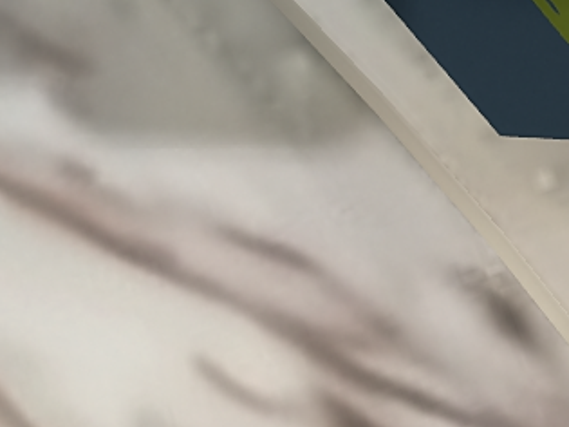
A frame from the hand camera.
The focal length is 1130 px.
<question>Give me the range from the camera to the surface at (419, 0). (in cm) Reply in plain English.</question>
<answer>From where the picture was taken, the surface at (419, 0) is about 15.6 cm away.</answer>
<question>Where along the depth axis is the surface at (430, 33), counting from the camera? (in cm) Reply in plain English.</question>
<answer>From the viewpoint of this photo, the surface at (430, 33) is 15.5 cm away.</answer>
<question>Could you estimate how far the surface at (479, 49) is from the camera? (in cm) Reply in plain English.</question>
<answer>From the lens, the surface at (479, 49) is about 15.4 cm away.</answer>
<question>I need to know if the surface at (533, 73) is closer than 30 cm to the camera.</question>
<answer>Yes</answer>
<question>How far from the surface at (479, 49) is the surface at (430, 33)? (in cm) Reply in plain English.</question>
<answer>Between the surface at (430, 33) and the surface at (479, 49), the distance is 0.7 cm.</answer>
